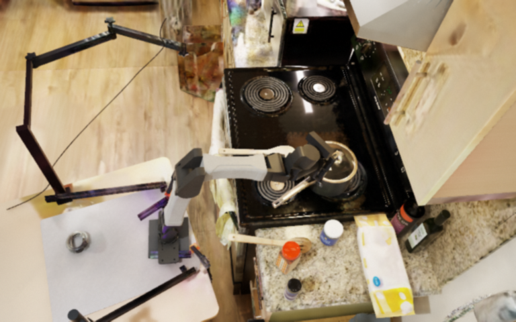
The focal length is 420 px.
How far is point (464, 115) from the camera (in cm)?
75.6
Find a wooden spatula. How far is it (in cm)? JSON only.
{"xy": [308, 243], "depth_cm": 148.5}
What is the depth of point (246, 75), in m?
1.868
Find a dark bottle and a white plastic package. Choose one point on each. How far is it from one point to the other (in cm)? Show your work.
Dark bottle: pixel (410, 219), depth ~ 141.5 cm
White plastic package: pixel (376, 261), depth ~ 141.9 cm
Difference across the image ~ 18.1 cm
Depth difference = 141.9 - 141.5 = 0.4 cm
Total distance = sqrt(difference across the image**2 + depth difference**2) = sqrt(18.1**2 + 0.4**2) = 18.1 cm
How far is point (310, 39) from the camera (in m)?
1.868
